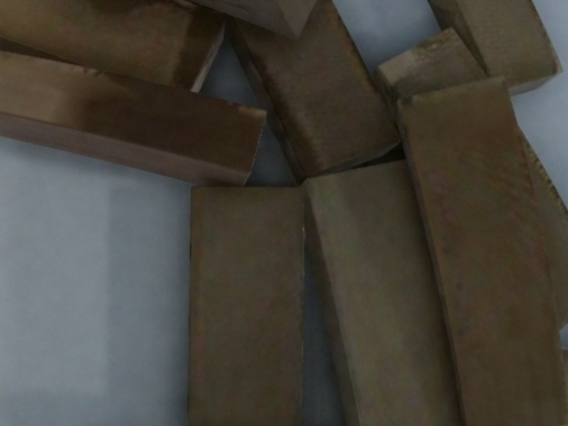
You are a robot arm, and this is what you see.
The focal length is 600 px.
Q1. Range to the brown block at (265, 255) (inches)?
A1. 4.5

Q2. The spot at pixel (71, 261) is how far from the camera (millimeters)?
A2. 121

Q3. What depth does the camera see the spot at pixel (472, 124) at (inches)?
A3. 4.3

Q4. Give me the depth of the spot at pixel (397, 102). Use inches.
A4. 4.4

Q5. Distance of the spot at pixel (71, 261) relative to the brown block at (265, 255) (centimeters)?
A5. 4.2

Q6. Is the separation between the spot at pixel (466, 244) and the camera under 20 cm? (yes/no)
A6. yes

